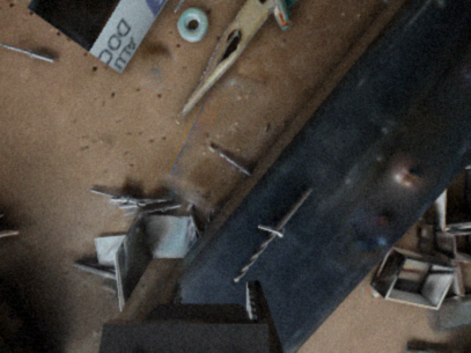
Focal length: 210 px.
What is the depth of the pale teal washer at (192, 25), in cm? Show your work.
Physical size ≈ 2.7 cm
Endpoints: (192, 7), (192, 41)
Apparent size = 41 − 7 = 34 px
Depth = focal length × physical size / apparent size = 210 × 2.7 / 34 = 16.7 cm
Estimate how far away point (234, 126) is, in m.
0.185
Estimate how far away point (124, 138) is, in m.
0.185
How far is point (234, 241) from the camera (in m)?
0.149
